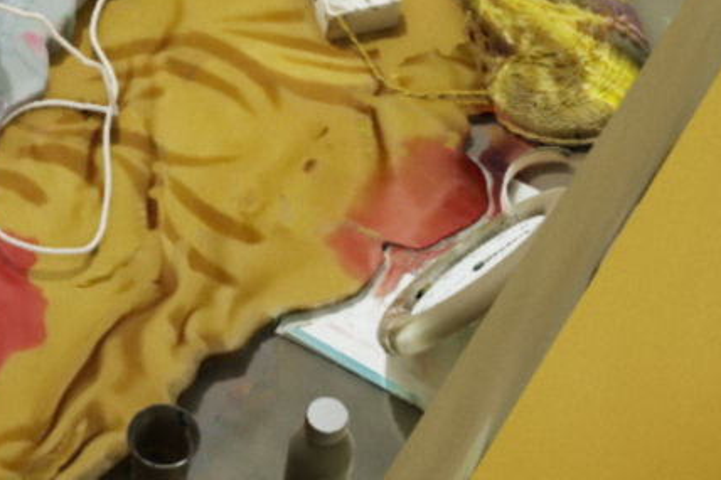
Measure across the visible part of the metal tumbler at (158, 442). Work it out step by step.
Actual span ≈ 7.1 cm
Opposite edges: (128, 442), (200, 442)
Apparent span = 200 − 128 = 72 px
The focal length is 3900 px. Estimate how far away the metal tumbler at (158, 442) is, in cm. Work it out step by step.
Depth = focal length × actual span ÷ apparent span = 3900 × 7.1 ÷ 72 = 384.6 cm
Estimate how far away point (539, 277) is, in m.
3.761
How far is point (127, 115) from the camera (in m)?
4.168
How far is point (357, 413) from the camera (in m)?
3.974
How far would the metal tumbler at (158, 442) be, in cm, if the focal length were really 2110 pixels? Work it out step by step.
Depth = focal length × actual span ÷ apparent span = 2110 × 7.1 ÷ 72 = 208.1 cm
